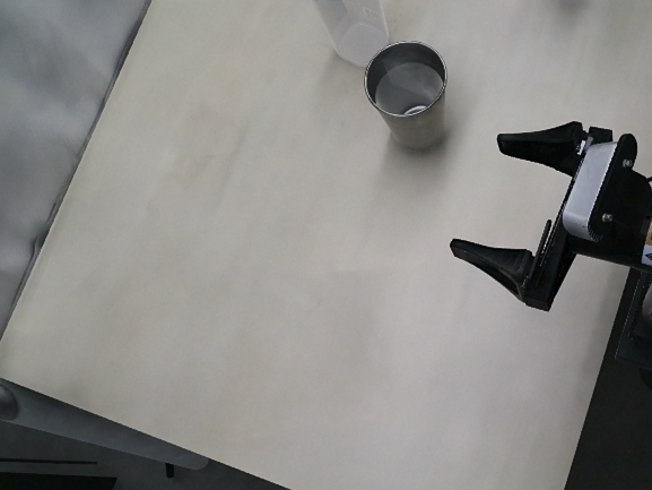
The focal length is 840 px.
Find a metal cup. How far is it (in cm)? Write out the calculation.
Location: (414, 70)
Edges: (366, 96), (444, 96)
Apparent span = 444 - 366 = 78 px
True span ≈ 8.2 cm
Distance = focal length · true span / apparent span = 840 · 8.2 / 78 = 88.3 cm
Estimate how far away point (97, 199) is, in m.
1.042
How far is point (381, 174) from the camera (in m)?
0.984
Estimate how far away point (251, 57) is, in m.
1.057
